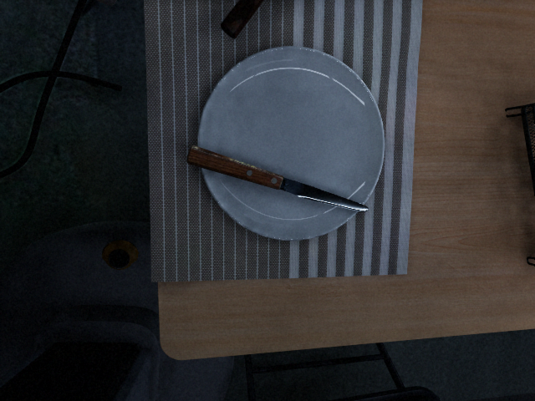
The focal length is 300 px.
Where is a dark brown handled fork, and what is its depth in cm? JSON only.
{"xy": [249, 7], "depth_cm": 27.3}
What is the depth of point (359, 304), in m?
0.367
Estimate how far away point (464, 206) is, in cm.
37.5
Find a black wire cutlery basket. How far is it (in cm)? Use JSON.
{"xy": [522, 109], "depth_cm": 34.3}
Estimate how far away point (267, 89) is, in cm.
31.8
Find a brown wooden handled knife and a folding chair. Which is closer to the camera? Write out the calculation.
Brown wooden handled knife: at (211, 161), depth ≈ 29.3 cm
Folding chair: at (425, 393), depth ≈ 62.8 cm
Depths: 29.3 < 62.8
Answer: brown wooden handled knife
